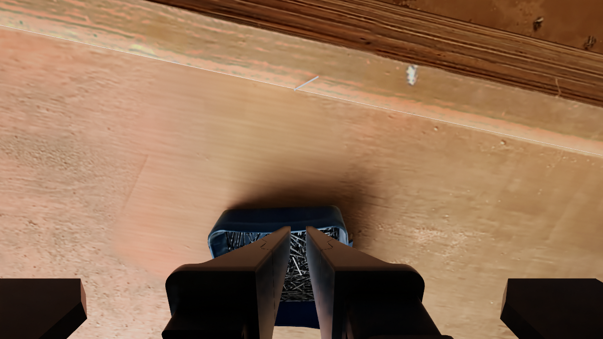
Question: Across and up/down, how far is the surface at (286, 287) from where the TCP is pointing in inches? Number only. Positive means left and up.
Answer: [0.5, -3.5]

Question: Is the blue nail tray located at (256, 218) sitting left or right of the fingertips?
Answer: left

Question: Is the blue nail tray located at (256, 218) beyond where the jaws end up after a 0.8 inches advance along their pointing direction? (yes/no)
Answer: Yes

Question: the surface at (305, 63) less than 11 inches from the end effector fingertips
(yes/no)
Answer: Yes

Question: How far must the fingertips go to be at the surface at (500, 113) in inches? Number only.
Answer: 7.0

